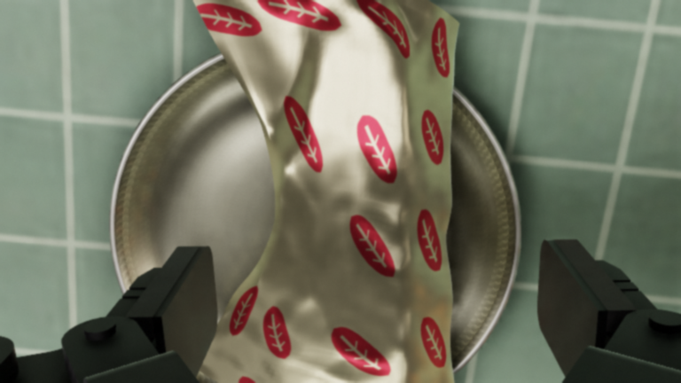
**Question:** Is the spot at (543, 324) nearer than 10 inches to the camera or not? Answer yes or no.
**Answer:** yes

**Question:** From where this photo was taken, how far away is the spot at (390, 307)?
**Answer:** The estimated depth of the spot at (390, 307) from the camera is 8.2 inches.

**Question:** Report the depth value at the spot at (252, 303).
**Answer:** As far as I can tell, the spot at (252, 303) is 8.7 inches from the camera.

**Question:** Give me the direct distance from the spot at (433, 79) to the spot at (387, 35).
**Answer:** Between the spot at (433, 79) and the spot at (387, 35), the distance is 0.8 inches.

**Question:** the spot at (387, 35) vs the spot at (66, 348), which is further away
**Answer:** Between the spot at (66, 348) and the spot at (387, 35), the one that lies farther from the camera is the spot at (387, 35).

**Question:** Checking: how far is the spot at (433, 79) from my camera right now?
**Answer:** From the lens, the spot at (433, 79) is about 7.8 inches away.

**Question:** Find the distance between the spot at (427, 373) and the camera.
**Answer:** The camera sees the spot at (427, 373) at a depth of 8.7 inches.

